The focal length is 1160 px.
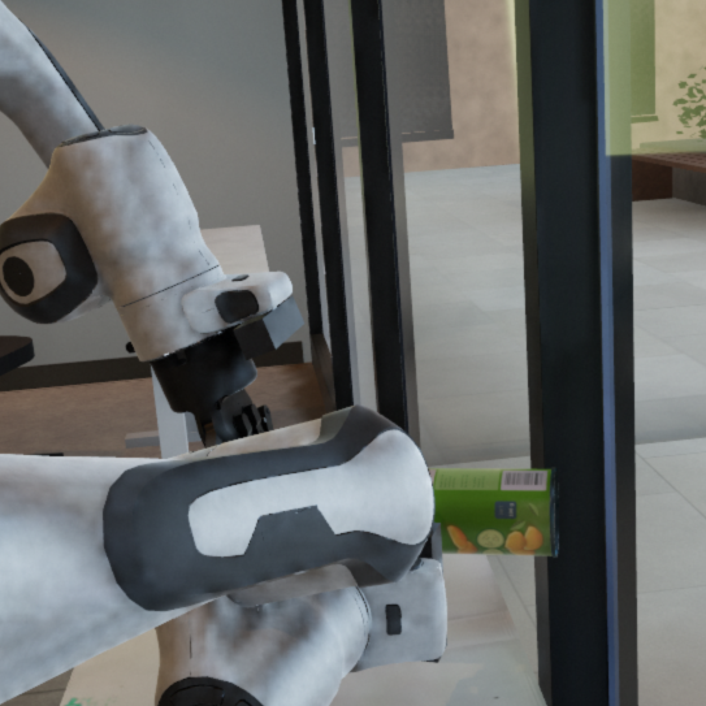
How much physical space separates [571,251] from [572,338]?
0.07m

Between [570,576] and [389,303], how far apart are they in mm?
1350

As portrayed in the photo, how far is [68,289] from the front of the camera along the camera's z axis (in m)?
0.89

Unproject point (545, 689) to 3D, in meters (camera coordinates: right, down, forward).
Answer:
(0.181, 0.317, 1.079)

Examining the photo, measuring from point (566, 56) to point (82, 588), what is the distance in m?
0.64

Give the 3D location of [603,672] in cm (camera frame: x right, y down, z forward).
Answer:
(23.1, 29.4, 105.4)

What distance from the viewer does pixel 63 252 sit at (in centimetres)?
88.0

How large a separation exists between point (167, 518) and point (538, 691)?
55.8 cm

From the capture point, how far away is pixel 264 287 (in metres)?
0.87

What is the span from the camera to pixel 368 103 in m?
2.25

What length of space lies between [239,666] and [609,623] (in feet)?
1.70

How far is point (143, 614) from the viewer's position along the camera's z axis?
47.0 cm

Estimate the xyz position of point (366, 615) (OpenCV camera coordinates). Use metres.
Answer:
(0.008, 0.166, 0.729)

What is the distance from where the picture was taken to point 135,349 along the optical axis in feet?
2.97

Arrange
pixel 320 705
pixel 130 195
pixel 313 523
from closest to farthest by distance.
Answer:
pixel 313 523 < pixel 320 705 < pixel 130 195

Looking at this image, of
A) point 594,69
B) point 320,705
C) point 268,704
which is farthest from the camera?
point 594,69

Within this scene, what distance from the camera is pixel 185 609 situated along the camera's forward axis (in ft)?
1.62

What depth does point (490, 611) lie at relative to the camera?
108.1 cm

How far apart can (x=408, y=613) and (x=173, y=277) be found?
31.3 centimetres

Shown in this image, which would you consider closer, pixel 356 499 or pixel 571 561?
pixel 356 499

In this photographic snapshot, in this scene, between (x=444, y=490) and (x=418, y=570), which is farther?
(x=444, y=490)

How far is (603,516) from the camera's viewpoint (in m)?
1.02
